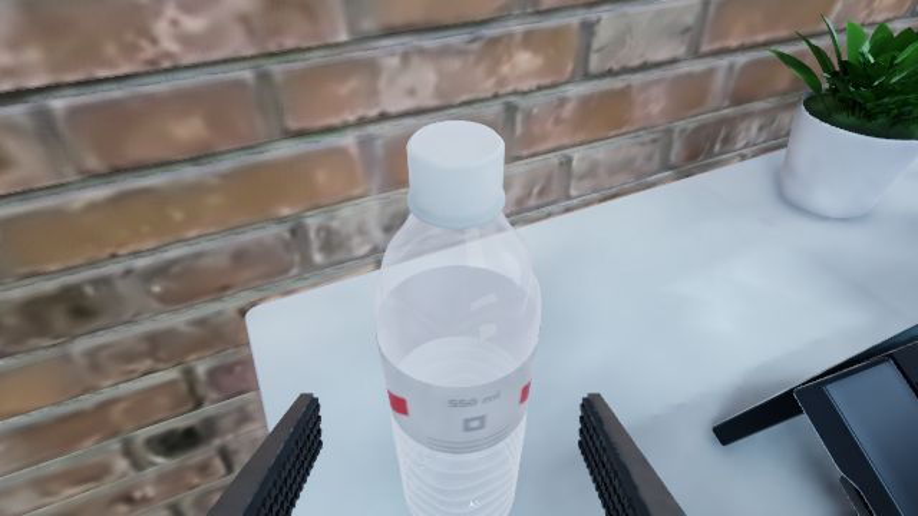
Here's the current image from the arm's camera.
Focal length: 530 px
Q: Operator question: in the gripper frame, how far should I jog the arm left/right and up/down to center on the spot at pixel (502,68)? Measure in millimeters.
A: To line the gripper up with the spot at pixel (502,68) in its own frame, it should move 37 mm to the right and 156 mm up.
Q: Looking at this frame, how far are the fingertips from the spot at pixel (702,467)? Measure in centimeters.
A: The fingertips are 20.5 cm from the spot at pixel (702,467).
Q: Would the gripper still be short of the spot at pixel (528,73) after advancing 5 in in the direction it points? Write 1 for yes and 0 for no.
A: 1
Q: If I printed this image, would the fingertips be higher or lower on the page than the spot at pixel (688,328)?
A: The fingertips are lower in the image.
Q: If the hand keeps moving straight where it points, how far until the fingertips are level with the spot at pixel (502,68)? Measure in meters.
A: Approx. 0.237 m.
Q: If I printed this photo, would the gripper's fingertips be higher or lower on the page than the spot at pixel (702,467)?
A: The gripper's fingertips are higher in the photo.
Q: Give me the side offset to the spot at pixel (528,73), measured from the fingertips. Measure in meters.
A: 0.058 m to the right.
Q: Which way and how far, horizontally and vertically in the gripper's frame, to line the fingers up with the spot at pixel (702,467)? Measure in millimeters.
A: The alignment correction needed for the spot at pixel (702,467) in the gripper's frame is 151 mm to the right and 95 mm down.
